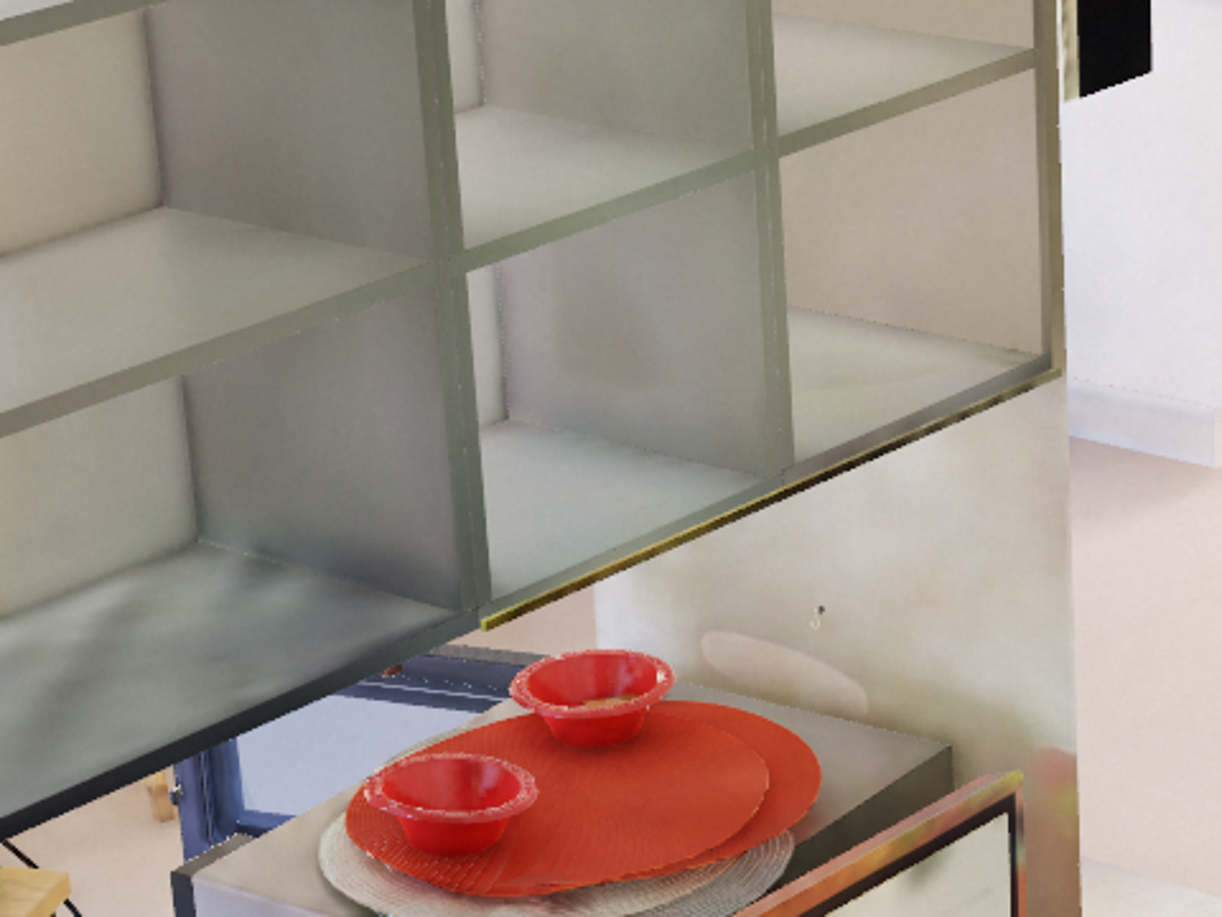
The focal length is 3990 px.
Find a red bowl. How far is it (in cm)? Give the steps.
Position in the image: (563, 686)
Endpoints: (512, 697), (661, 697)
Apparent span = 661 − 512 = 149 px
Real span ≈ 13.6 cm
Depth = focal length × real span ÷ apparent span = 3990 × 13.6 ÷ 149 = 364.2 cm
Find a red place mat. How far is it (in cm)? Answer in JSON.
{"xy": [780, 760], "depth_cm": 356.8}
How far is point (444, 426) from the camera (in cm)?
287.7
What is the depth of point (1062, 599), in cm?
350.6
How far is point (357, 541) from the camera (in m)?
2.978
